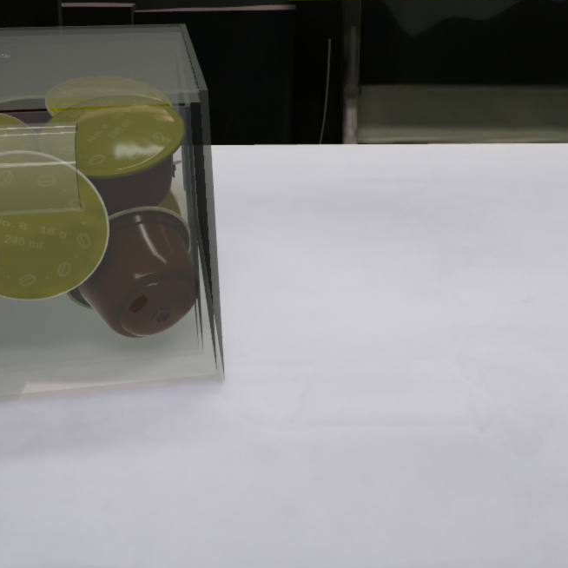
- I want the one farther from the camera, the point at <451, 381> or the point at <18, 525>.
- The point at <451, 381>
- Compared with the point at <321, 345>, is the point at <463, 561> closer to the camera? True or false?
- True
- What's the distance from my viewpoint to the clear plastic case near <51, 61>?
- About 31.1cm
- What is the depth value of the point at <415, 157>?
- About 57.5cm
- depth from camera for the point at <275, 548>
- About 21.7cm
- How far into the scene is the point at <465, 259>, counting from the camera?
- About 40.0cm
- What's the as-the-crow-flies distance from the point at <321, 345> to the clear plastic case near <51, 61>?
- About 15.8cm
